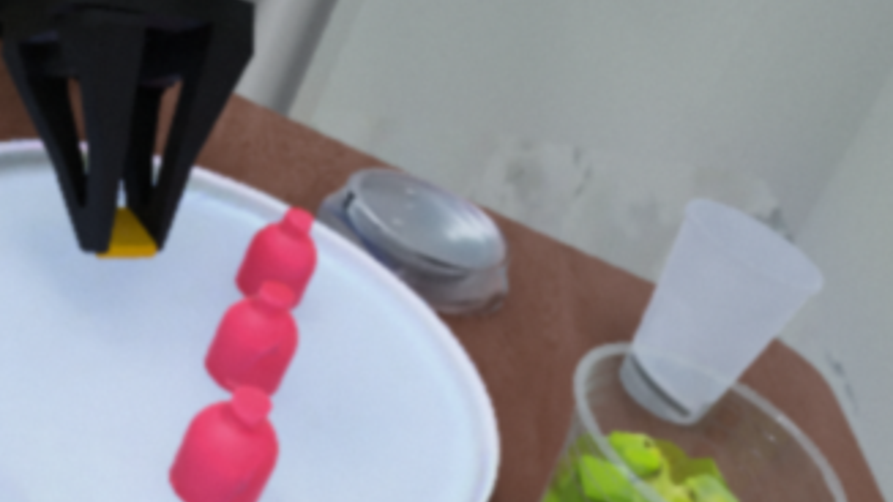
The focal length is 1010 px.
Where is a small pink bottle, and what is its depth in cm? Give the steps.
Location: (228, 462)
Endpoints: (185, 429), (272, 472)
Size in pixels = √((272 − 185)² + (472 − 429)²) = 97 px
Actual size ≈ 2.8 cm
Distance = focal length × actual size ÷ size in pixels = 1010 × 2.8 ÷ 97 = 29.2 cm
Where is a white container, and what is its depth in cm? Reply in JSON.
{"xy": [716, 309], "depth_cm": 43.1}
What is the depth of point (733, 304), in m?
0.427
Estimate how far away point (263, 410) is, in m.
0.270
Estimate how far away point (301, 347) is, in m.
0.375
